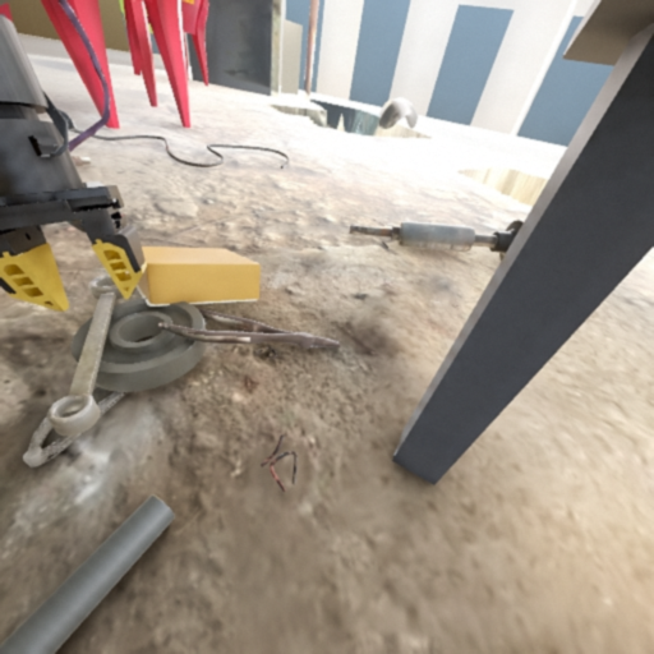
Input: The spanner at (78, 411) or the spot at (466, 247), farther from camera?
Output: the spot at (466, 247)
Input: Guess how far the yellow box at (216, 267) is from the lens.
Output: 36.5 centimeters
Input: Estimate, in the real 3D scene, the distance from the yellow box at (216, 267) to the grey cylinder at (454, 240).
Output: 50.9 centimeters
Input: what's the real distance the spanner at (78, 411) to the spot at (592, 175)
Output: 33.4 centimeters
